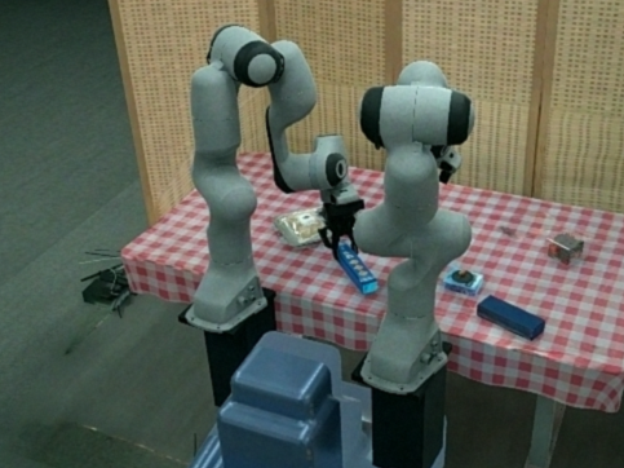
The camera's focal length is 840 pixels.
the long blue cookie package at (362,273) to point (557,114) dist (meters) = 0.99
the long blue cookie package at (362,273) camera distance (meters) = 2.21
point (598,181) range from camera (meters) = 2.80
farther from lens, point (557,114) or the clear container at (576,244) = point (557,114)
